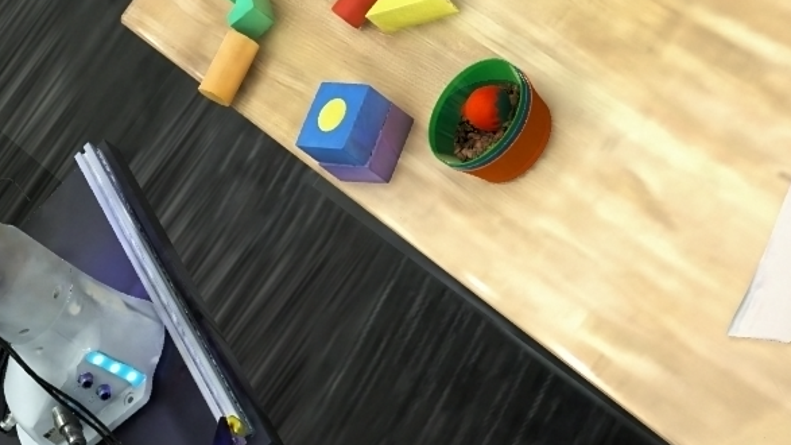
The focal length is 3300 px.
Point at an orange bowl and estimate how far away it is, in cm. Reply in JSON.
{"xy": [535, 135], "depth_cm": 327.3}
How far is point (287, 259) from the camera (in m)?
5.063
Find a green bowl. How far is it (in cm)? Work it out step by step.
Pixel: (444, 150)
Edge pixels: (444, 163), (510, 63)
Size in the image = √((510 - 444)² + (163 - 63)²) = 120 px
Real size ≈ 12.0 cm
Depth = focal length · real size / size in the image = 3300 · 12.0 / 120 = 330.0 cm
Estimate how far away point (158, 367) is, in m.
3.712
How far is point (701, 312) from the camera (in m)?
3.043
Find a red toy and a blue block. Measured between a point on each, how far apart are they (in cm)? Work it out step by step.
Red toy: at (489, 104), depth ≈ 328.5 cm
Blue block: at (311, 139), depth ≈ 342.8 cm
Gap across the image ≈ 18.1 cm
Depth gap = 342.8 - 328.5 = 14.3 cm
Total distance = √(gap across the image² + depth gap²) = √(18.1² + 14.3²) = 23.1 cm
